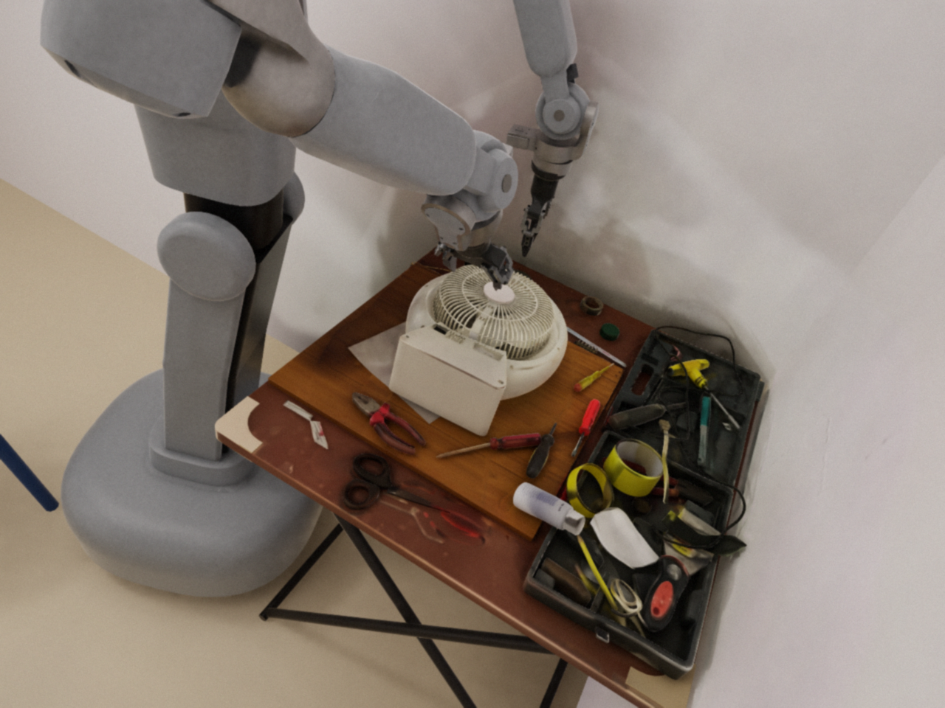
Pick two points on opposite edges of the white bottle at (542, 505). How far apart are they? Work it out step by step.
Real size ≈ 8.3 cm
Opposite edges: (515, 491), (565, 517)
Size in pixels = √((565 − 515)² + (517 − 491)²) = 56 px
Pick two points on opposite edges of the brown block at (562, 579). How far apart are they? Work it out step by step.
Real size ≈ 7.8 cm
Opposite edges: (542, 563), (589, 600)
Size in pixels = √((589 − 542)² + (600 − 563)²) = 60 px
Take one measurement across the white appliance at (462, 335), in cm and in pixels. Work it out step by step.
Real size ≈ 27.2 cm
Opposite edges: (409, 309), (548, 378)
Size in pixels = √((548 − 409)² + (378 − 309)²) = 155 px
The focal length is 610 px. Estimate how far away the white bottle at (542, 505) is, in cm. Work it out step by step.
Depth = focal length × real size / size in pixels = 610 × 8.3 / 56 = 90.4 cm
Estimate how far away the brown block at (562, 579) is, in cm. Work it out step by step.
Depth = focal length × real size / size in pixels = 610 × 7.8 / 60 = 79.3 cm
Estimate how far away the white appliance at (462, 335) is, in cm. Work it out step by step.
Depth = focal length × real size / size in pixels = 610 × 27.2 / 155 = 107.0 cm
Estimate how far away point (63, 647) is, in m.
1.314
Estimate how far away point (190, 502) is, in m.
1.318
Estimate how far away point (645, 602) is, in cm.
83.4
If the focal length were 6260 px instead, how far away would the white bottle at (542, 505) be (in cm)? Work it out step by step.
Depth = focal length × real size / size in pixels = 6260 × 8.3 / 56 = 927.8 cm
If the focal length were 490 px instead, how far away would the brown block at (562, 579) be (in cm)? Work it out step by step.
Depth = focal length × real size / size in pixels = 490 × 7.8 / 60 = 63.7 cm
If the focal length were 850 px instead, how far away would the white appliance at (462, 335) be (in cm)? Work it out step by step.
Depth = focal length × real size / size in pixels = 850 × 27.2 / 155 = 149.2 cm
